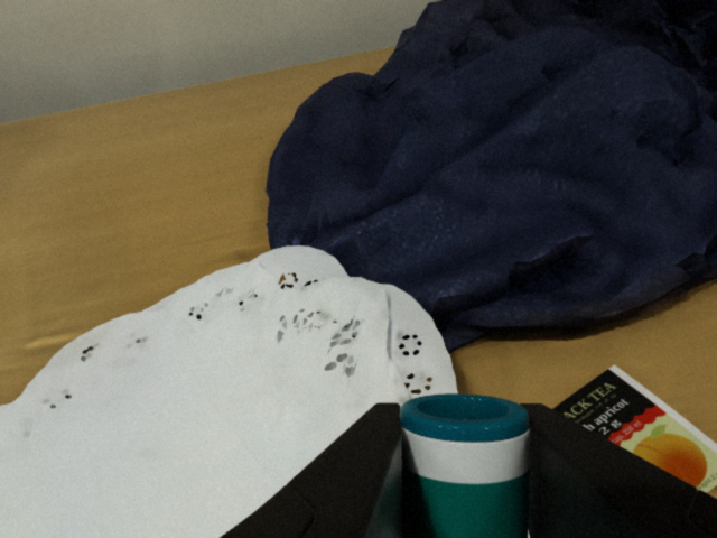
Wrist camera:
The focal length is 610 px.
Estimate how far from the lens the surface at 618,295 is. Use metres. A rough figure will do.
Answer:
0.30
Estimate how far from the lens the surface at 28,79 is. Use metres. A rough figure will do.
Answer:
0.67
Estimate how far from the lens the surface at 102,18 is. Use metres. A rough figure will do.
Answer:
0.64
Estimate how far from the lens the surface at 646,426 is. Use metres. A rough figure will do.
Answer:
0.26
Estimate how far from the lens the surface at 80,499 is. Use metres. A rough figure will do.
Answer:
0.27
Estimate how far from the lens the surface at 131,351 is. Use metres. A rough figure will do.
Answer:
0.34
